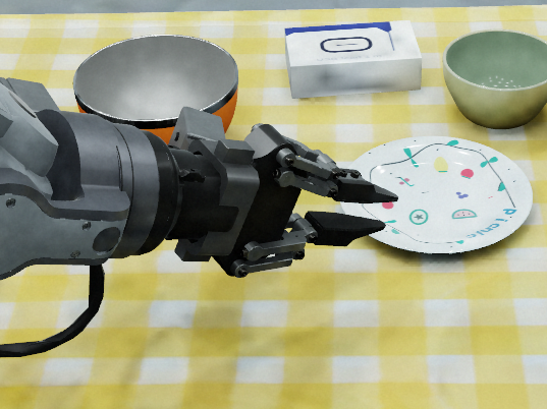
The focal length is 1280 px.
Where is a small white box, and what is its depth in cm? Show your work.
Location: (367, 56)
Edges: (286, 63), (420, 54)
Size in pixels = sqrt((420 - 286)**2 + (63 - 54)**2) = 134 px
Actual size ~ 11.1 cm
Depth = focal length * actual size / size in pixels = 1280 * 11.1 / 134 = 106.0 cm
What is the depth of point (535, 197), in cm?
95.0
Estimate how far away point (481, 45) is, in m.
1.047
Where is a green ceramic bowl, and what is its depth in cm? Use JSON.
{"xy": [515, 75], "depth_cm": 105.2}
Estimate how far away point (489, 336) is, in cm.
83.2
